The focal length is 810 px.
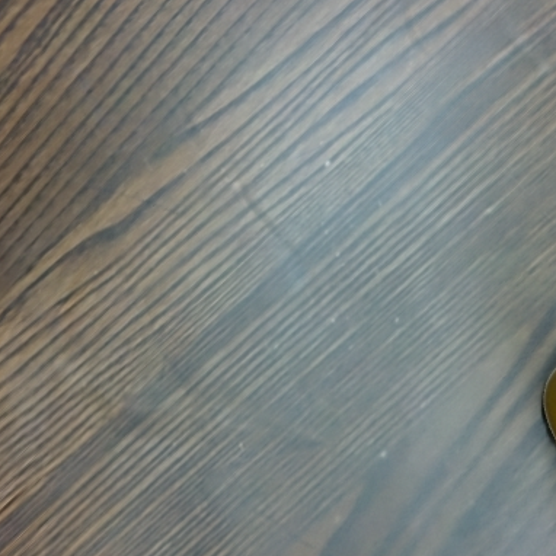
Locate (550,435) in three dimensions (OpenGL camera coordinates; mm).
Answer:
(113, -65, -328)

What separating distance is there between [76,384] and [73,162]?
97mm

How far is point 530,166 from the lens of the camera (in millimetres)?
345

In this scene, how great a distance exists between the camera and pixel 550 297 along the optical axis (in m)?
0.336

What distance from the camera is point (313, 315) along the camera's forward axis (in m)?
0.344

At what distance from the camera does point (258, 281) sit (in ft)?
1.142

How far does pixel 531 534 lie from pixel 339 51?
0.723 ft

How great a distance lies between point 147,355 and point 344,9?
6.81 inches

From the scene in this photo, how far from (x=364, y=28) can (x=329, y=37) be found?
0.016m

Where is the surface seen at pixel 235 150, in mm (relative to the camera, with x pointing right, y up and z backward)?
(-18, 55, -357)

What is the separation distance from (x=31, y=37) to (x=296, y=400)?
0.200 metres

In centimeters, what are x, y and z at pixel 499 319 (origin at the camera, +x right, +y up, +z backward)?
(9.3, -1.7, -33.7)

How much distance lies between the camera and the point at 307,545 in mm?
331

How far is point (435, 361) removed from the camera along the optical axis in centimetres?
33.6

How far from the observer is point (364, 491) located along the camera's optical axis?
0.332m

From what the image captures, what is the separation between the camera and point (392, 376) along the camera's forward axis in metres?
0.337

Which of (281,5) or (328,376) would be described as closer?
(328,376)

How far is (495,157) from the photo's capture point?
0.346 m

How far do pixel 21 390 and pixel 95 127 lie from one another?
0.391 ft
